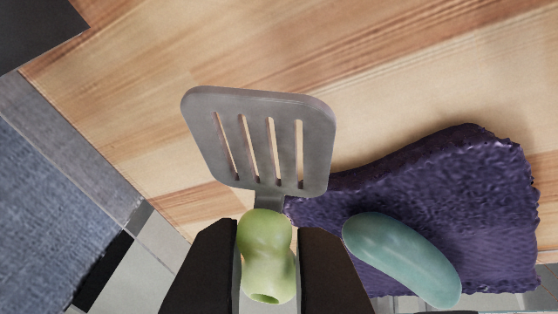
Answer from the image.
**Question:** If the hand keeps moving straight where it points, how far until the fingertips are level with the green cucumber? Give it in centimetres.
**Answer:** 1.9cm

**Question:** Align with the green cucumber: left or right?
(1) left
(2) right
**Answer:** 2

